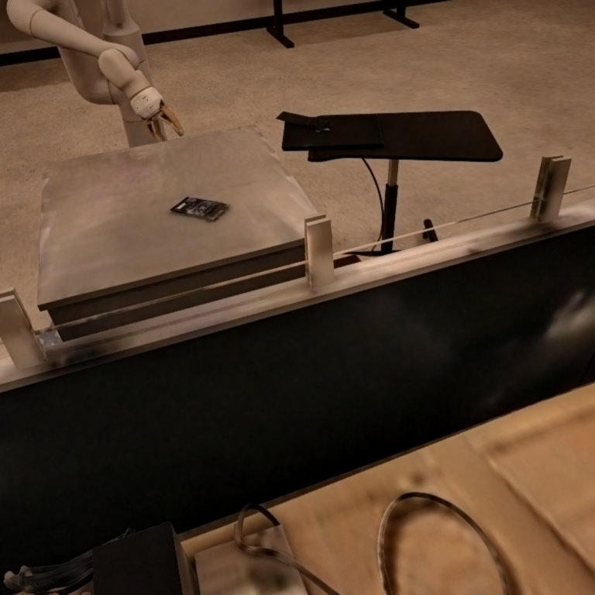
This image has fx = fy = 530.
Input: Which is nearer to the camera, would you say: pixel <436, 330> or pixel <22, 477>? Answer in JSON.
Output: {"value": "pixel <22, 477>"}
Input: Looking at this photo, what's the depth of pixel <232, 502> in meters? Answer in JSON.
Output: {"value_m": 1.44}
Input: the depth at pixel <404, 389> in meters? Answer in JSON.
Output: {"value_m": 1.39}
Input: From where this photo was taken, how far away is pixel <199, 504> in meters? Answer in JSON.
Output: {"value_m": 1.39}
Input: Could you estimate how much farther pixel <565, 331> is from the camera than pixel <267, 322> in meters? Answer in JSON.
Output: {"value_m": 0.44}
